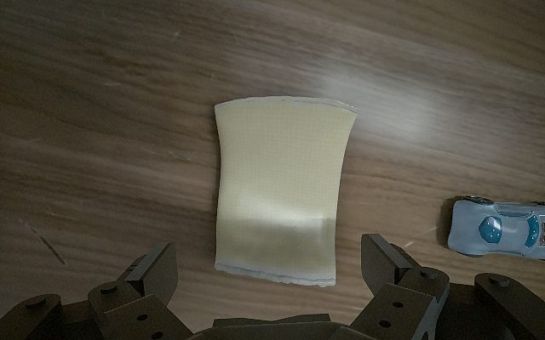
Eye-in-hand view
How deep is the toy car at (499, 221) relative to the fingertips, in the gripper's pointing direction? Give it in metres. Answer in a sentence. The forward offset of the toy car at (499, 221) from the gripper's fingertips along the tool axis is 0.021 metres.
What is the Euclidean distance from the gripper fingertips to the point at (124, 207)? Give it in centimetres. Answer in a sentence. The point at (124, 207) lies roughly 9.8 centimetres from the fingertips.
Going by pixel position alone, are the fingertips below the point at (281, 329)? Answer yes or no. No.
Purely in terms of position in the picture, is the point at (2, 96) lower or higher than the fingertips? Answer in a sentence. In the picture, the point at (2, 96) appears higher than the fingertips.
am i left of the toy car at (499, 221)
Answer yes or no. yes
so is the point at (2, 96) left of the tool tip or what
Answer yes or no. yes
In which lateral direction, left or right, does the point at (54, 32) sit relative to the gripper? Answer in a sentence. To bring the tool in line with the point at (54, 32), nudge it left.
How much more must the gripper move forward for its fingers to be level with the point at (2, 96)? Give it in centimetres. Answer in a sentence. Counting only the direction the gripper points, the point at (2, 96) is ahead of the jaw tips by 4.4 centimetres.
